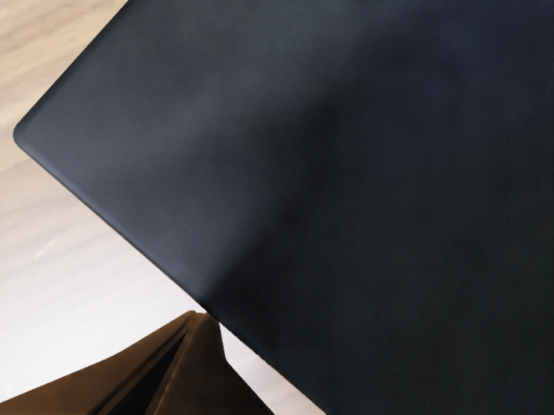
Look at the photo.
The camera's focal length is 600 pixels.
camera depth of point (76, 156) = 0.097 m
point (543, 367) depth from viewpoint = 0.101 m
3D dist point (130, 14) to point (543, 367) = 0.091 m
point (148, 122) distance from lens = 0.097 m
